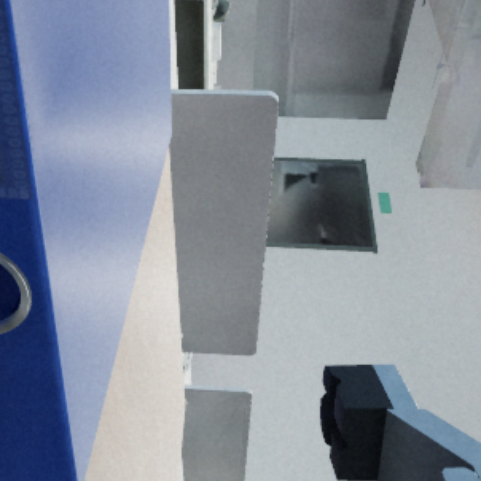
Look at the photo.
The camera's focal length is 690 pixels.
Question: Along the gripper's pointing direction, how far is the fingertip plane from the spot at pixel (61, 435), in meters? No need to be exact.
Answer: about 0.02 m

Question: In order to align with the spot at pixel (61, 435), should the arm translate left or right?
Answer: left

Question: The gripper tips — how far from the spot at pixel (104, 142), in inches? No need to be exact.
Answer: about 3 in

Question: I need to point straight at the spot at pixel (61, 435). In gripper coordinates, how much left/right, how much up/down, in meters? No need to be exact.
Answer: left 0.02 m and down 0.03 m

